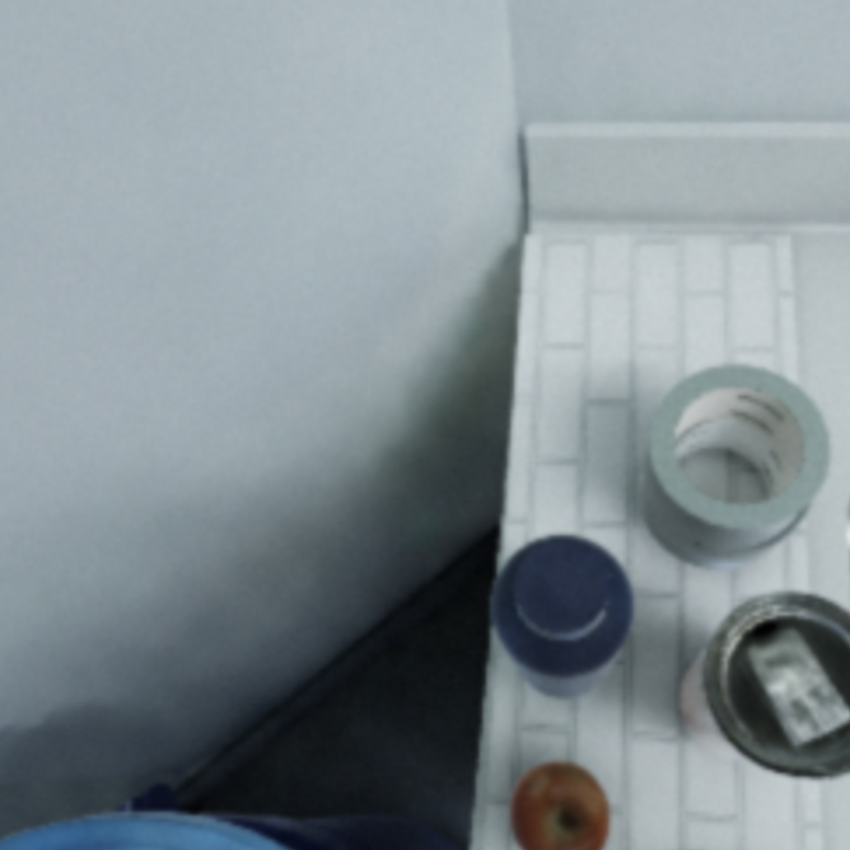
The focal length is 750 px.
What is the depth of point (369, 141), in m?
0.483
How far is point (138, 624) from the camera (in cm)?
79.8
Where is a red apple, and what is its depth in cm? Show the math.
Position in the image: (547, 795)
Edge pixels: (511, 815), (608, 815)
Size in pixels = 608 - 511 = 97 px
Real size ≈ 5.9 cm
Depth = focal length × real size / size in pixels = 750 × 5.9 / 97 = 45.6 cm
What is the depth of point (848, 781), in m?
0.500
